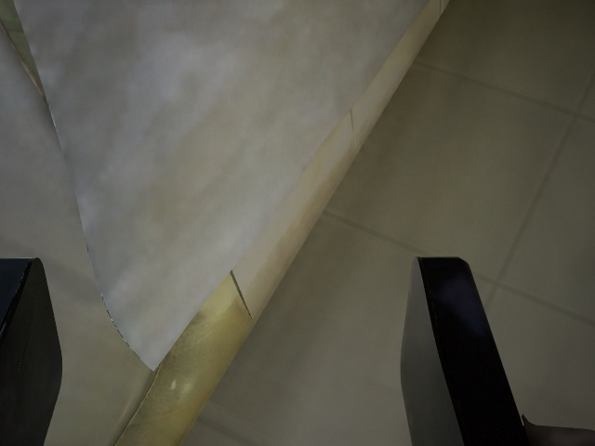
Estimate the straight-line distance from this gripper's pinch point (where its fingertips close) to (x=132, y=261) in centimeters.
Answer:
16.0

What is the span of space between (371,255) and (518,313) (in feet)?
0.25

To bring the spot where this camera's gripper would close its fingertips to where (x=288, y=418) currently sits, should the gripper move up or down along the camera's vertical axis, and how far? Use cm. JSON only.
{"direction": "down", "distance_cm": 7.8}

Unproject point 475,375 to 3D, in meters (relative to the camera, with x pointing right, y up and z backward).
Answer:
(0.018, -0.016, -0.084)

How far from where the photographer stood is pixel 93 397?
0.35 m

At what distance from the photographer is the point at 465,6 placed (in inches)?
18.83

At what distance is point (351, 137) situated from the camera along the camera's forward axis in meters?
0.42

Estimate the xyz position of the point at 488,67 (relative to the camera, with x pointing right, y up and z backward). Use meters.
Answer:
(0.107, 0.087, -0.454)

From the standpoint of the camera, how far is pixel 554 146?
423 mm

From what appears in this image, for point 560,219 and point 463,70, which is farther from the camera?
point 463,70

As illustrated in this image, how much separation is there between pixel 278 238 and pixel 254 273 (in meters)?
0.02

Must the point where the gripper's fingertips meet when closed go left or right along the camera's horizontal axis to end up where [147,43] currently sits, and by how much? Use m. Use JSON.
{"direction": "left", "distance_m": 0.033}

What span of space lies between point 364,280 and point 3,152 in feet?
0.65

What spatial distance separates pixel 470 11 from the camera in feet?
1.56

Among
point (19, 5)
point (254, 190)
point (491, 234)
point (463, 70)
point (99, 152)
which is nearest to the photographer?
point (19, 5)

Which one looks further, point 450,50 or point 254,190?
point 450,50

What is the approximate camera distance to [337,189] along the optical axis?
424 millimetres

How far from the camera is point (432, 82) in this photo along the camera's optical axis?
45.3 cm

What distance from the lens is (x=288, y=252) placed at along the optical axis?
395mm

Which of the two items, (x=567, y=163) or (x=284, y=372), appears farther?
(x=567, y=163)

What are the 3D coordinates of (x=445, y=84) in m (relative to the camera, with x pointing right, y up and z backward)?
(0.082, 0.077, -0.451)

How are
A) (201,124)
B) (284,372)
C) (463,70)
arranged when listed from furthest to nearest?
(463,70) → (284,372) → (201,124)

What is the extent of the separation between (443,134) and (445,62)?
5.0 cm

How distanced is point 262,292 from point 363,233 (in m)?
0.06

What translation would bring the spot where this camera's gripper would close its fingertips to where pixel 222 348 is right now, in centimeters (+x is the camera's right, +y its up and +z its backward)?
(-2.5, -4.8, -26.2)

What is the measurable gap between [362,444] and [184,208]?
144 mm

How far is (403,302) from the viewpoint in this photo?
0.39m
